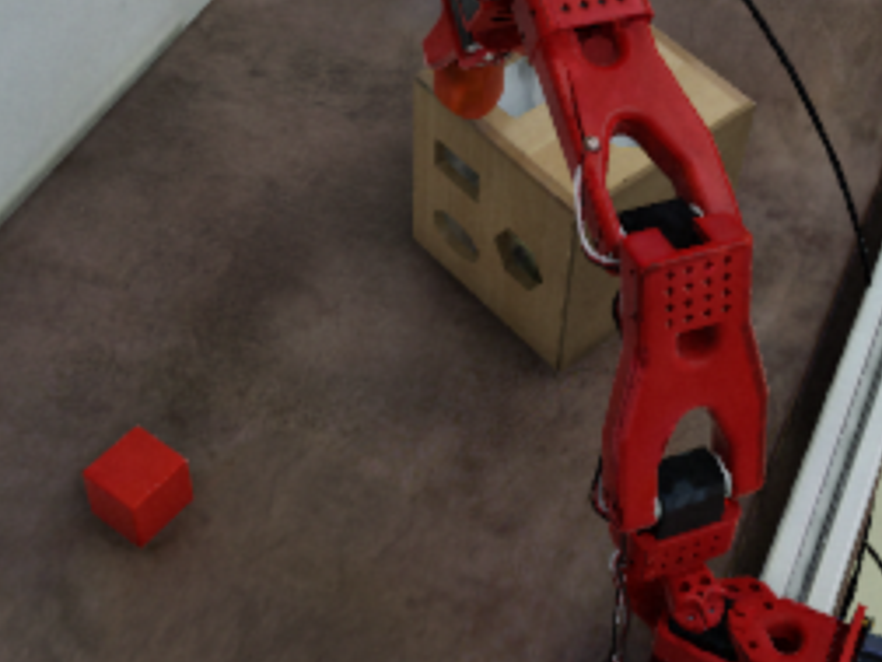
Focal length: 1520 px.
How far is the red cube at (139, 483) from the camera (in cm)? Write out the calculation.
Real size ≈ 5.3 cm
Edge pixels: (102, 521), (171, 452)
Size in pixels = √((171 − 102)² + (521 − 452)²) = 98 px
Distance = focal length × real size / size in pixels = 1520 × 5.3 / 98 = 82.2 cm
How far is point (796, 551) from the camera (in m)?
0.788
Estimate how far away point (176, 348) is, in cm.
87.4
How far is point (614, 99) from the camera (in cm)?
63.3
